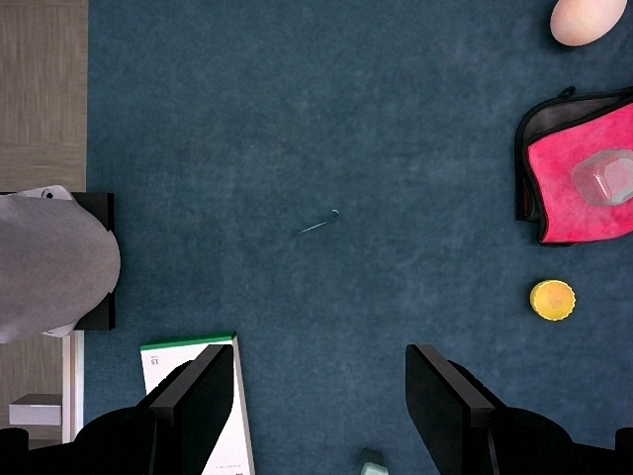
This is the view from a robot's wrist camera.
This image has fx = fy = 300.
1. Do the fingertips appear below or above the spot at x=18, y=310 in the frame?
below
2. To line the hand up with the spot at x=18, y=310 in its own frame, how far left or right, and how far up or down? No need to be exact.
27 cm to the left, 3 cm down
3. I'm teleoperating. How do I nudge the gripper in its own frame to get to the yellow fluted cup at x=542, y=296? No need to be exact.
28 cm to the right, 4 cm down, 28 cm forward
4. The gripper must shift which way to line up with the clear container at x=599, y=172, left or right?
right
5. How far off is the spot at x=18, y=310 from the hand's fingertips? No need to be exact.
33 cm
